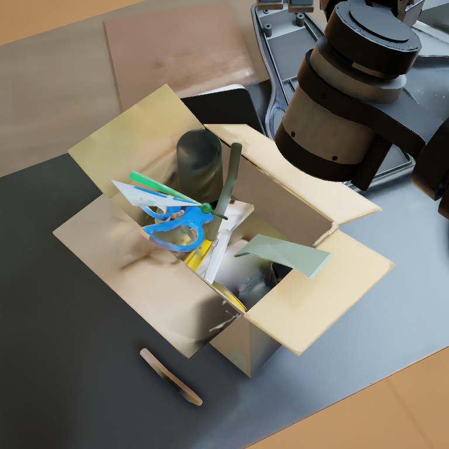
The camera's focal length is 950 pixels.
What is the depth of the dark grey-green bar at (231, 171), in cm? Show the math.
Actual size ≈ 7.2 cm
Edges: (221, 213), (238, 142)
Apparent size = √((238 − 221)² + (213 − 142)²) = 73 px
Depth = focal length × actual size ÷ apparent size = 950 × 7.2 ÷ 73 = 93.7 cm
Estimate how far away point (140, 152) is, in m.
0.923
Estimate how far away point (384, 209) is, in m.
1.041
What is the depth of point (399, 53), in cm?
60.3
